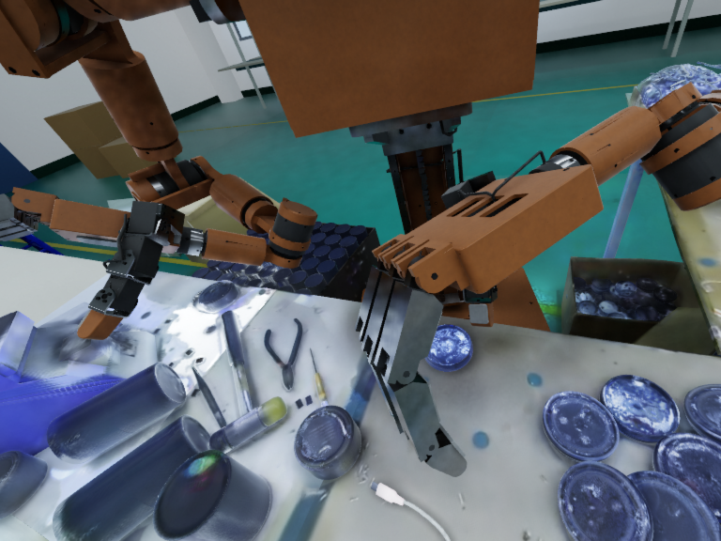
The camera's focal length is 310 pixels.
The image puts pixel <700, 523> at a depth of 19.1 centimeters.
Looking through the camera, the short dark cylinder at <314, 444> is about 32.9 centimeters away.
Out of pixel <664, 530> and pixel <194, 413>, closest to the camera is pixel <664, 530>.
